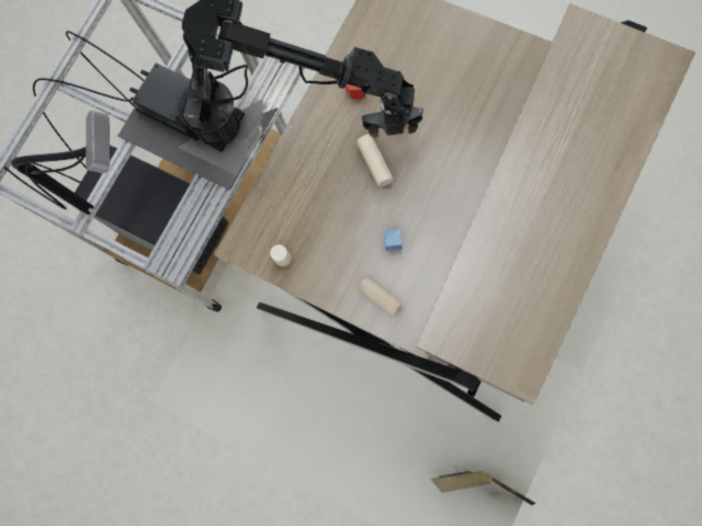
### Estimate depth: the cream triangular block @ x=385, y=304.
Approx. 128 cm

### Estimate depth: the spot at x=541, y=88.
Approx. 121 cm

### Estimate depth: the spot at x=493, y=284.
Approx. 114 cm

